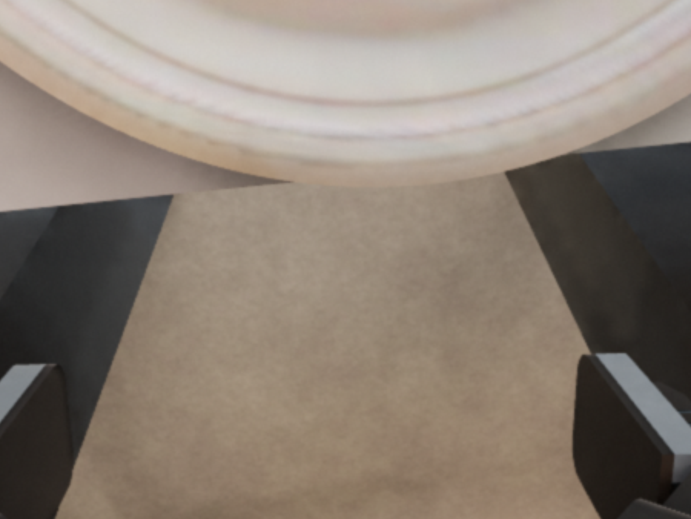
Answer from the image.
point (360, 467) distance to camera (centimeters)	121.0
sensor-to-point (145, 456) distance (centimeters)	119.3
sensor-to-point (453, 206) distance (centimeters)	102.8
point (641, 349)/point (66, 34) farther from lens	point (641, 349)
